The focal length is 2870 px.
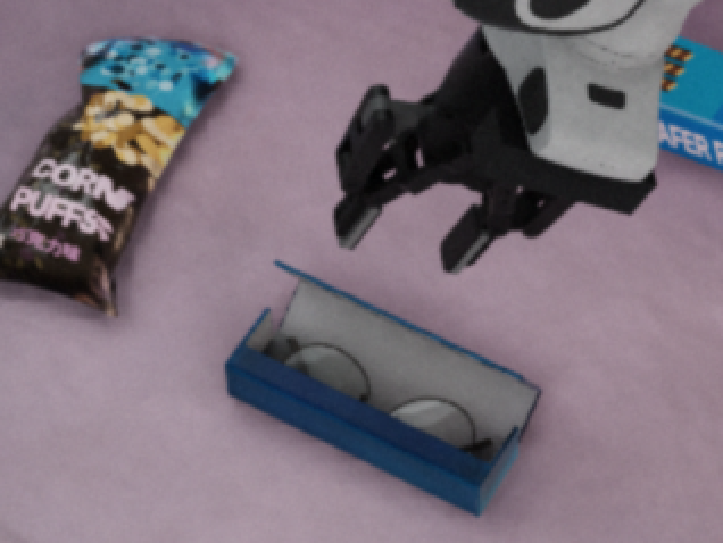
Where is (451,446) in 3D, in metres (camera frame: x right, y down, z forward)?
(0.049, 0.096, 1.569)

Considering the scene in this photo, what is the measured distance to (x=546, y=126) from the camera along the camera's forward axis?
1.37m

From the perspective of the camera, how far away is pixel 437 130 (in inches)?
57.81

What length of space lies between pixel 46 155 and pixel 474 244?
0.936 ft

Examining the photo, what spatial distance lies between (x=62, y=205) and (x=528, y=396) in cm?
29.3

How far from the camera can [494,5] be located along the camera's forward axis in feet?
4.27

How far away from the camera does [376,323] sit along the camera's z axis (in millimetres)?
1631

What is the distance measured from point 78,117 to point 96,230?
3.46 inches

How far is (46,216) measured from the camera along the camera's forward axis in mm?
1659

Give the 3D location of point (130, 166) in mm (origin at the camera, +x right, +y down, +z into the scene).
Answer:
(-135, -61, 1685)

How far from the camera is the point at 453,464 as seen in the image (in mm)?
1562

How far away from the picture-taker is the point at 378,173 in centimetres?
151.0

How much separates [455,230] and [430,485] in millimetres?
141

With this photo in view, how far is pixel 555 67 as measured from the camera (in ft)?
4.54
